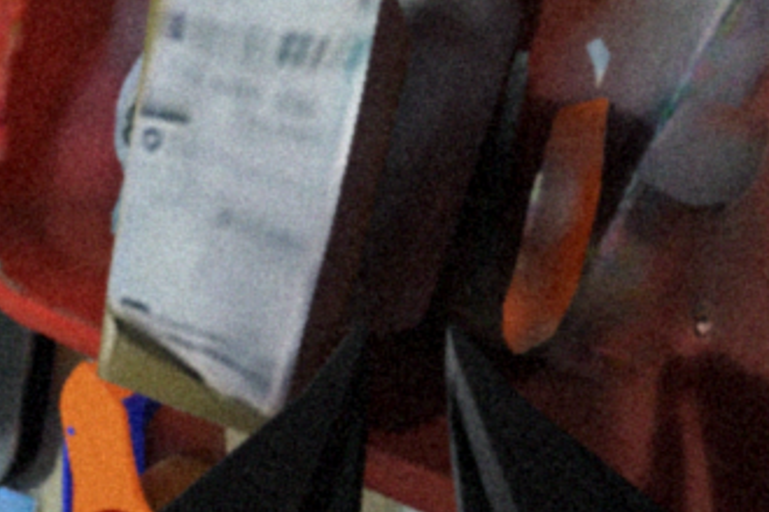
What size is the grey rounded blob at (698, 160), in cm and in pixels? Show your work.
Real span ~ 4.4 cm
Edge pixels: (684, 202), (720, 102)
Span in pixels = sqrt((720 - 684)**2 + (202 - 102)**2) = 106 px
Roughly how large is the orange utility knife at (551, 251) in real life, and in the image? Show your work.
Real span ~ 12.8 cm
Edge pixels: (526, 351), (589, 100)
Span in pixels = sqrt((589 - 526)**2 + (351 - 100)**2) = 259 px
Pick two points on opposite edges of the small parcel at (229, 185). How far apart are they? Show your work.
Real span ~ 7.9 cm
Edge pixels: (126, 170), (372, 207)
Span in pixels = sqrt((372 - 126)**2 + (207 - 170)**2) = 249 px
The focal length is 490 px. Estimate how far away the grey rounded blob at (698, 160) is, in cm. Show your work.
Distance from the camera = focal length * real span / span in pixels = 490 * 4.4 / 106 = 20.3 cm
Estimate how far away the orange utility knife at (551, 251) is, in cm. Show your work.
Distance from the camera = focal length * real span / span in pixels = 490 * 12.8 / 259 = 24.2 cm
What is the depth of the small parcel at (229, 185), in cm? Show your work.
Distance from the camera = focal length * real span / span in pixels = 490 * 7.9 / 249 = 15.5 cm
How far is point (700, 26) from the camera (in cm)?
22.7
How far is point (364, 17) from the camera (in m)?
0.128
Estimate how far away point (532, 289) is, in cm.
25.0
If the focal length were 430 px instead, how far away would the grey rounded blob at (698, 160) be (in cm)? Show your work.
Distance from the camera = focal length * real span / span in pixels = 430 * 4.4 / 106 = 17.8 cm
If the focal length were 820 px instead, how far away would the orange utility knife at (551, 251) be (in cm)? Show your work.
Distance from the camera = focal length * real span / span in pixels = 820 * 12.8 / 259 = 40.5 cm
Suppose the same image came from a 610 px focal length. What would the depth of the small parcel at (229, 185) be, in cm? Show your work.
Distance from the camera = focal length * real span / span in pixels = 610 * 7.9 / 249 = 19.4 cm
